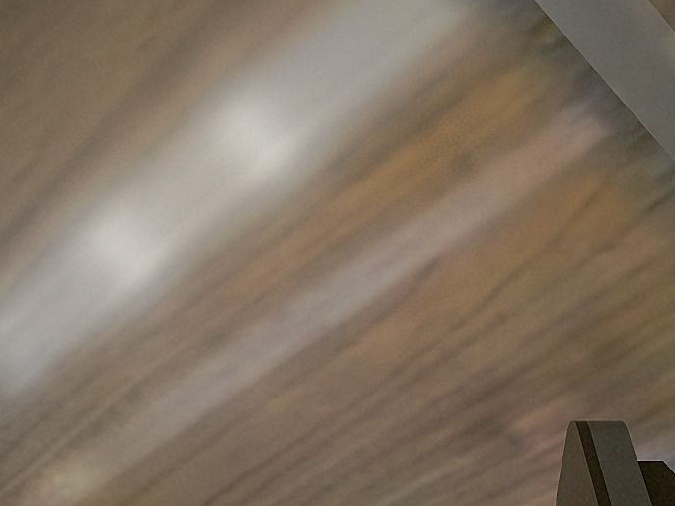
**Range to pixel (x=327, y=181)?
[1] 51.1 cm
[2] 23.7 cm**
2

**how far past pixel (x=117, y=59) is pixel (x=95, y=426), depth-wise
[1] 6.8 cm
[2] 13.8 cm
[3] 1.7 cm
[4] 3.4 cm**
1

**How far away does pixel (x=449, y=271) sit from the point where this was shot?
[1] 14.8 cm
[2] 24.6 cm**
2

